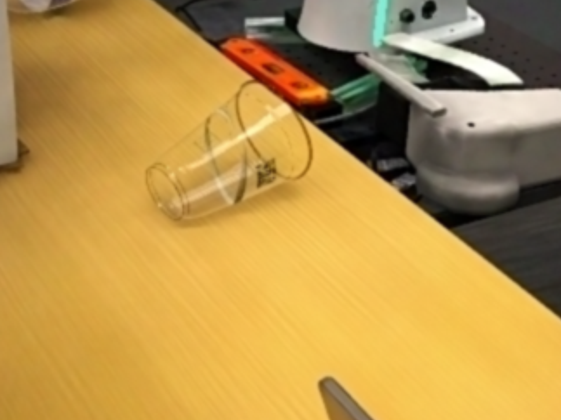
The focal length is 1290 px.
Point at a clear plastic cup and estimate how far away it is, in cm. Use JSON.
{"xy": [249, 158], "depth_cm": 98.8}
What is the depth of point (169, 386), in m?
0.814
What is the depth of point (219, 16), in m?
1.714
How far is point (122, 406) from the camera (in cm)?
79.3
